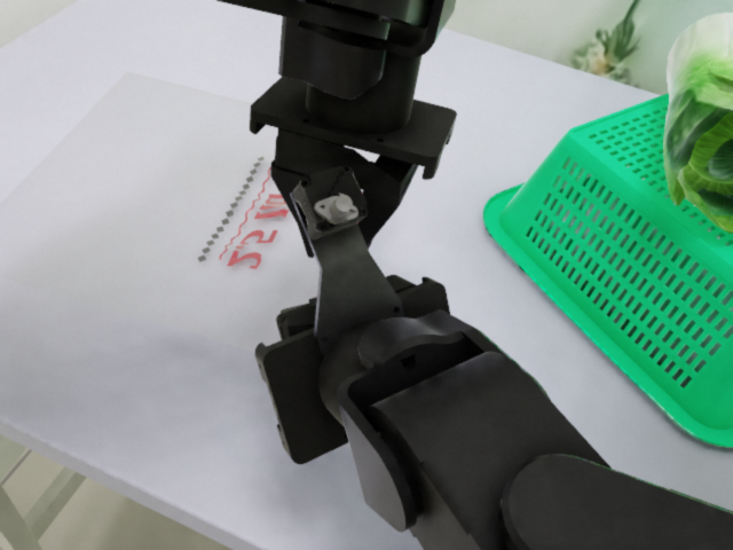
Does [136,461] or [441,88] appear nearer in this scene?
[136,461]

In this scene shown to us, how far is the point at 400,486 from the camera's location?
25.5 cm

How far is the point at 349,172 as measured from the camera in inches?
12.53

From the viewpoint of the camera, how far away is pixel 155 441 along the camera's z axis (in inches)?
16.65

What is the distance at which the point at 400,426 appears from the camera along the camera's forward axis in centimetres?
25.8

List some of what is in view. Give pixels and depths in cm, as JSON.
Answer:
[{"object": "green plastic basket", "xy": [575, 156], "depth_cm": 50.4}]

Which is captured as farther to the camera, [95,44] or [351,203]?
[95,44]

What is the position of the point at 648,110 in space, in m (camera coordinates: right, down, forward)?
(0.218, -0.127, 0.542)

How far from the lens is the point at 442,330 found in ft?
1.04

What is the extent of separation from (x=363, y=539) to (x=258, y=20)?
1.876 feet

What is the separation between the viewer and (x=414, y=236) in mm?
563

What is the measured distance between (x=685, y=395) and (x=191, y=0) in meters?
0.64

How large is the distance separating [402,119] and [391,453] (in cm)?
18.3

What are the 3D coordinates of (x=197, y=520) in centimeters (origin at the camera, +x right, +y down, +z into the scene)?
(-9.6, 14.0, 39.9)

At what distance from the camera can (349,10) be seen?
0.898 feet

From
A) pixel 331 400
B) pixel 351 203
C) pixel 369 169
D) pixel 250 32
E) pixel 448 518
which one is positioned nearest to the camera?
pixel 448 518

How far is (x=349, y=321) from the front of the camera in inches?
13.33

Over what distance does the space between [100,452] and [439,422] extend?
247 millimetres
